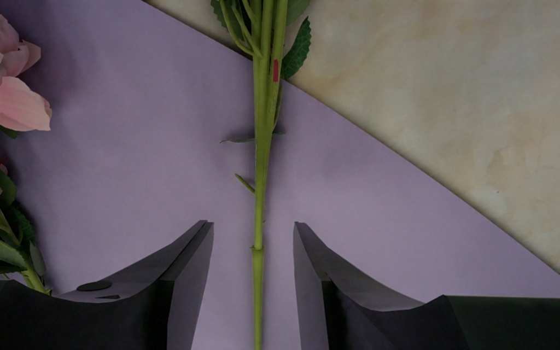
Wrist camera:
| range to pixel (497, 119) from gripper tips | 123 millimeters |
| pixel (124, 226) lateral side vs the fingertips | left |
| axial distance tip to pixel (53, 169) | 38 millimeters |
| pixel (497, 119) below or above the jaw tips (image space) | above |
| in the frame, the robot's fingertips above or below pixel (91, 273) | above |
